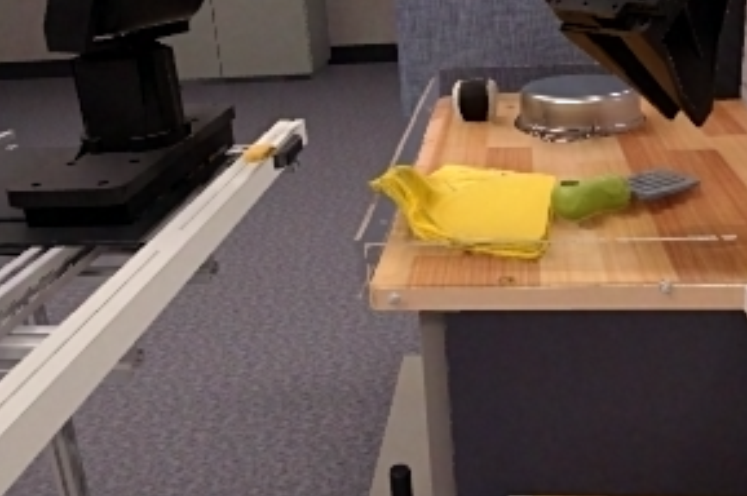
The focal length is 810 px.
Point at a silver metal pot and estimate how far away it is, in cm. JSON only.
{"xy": [549, 96], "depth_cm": 58.4}
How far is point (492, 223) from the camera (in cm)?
42.1
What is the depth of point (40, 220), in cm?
46.3
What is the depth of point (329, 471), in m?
1.18
